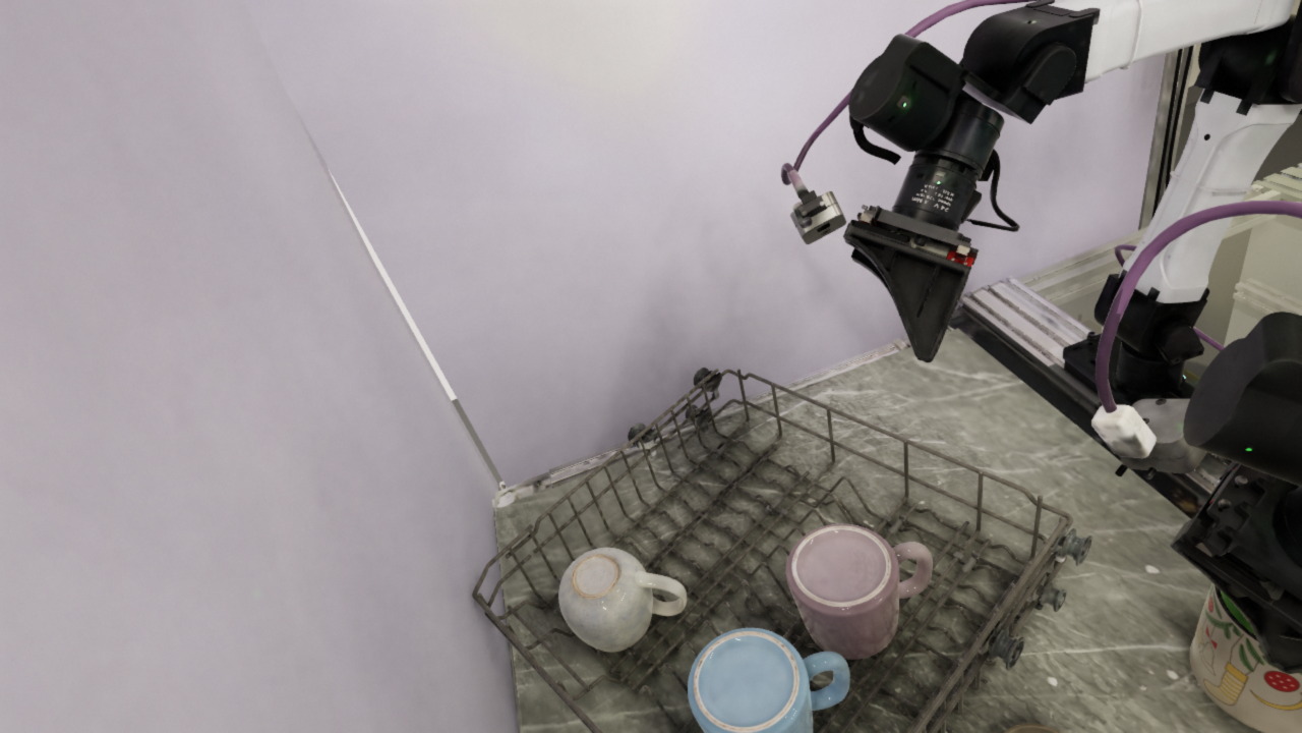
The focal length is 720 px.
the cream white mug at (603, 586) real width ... 4 in
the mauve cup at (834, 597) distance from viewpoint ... 26 in
